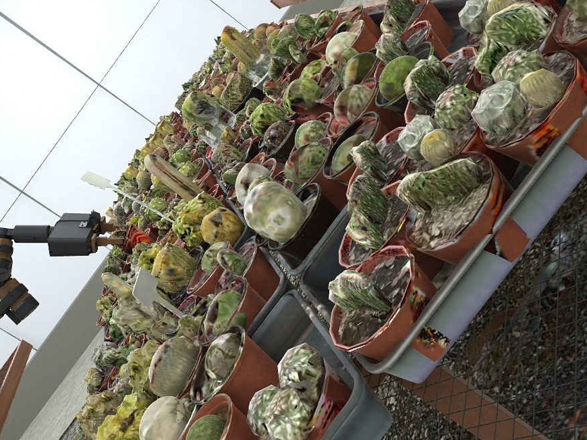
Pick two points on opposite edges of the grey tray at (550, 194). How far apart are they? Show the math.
Physical size ~ 23.2 cm
Edges: (381, 373), (577, 153)
Size in the image = sqrt((577 - 381)**2 + (373 - 153)**2) = 295 px
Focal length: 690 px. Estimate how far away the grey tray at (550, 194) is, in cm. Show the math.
Depth = focal length * physical size / size in the image = 690 * 23.2 / 295 = 54.3 cm
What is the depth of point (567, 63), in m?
0.550
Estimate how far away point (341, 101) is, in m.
0.887
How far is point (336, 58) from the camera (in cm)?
105.4
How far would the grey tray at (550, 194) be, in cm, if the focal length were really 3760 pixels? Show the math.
Depth = focal length * physical size / size in the image = 3760 * 23.2 / 295 = 295.7 cm
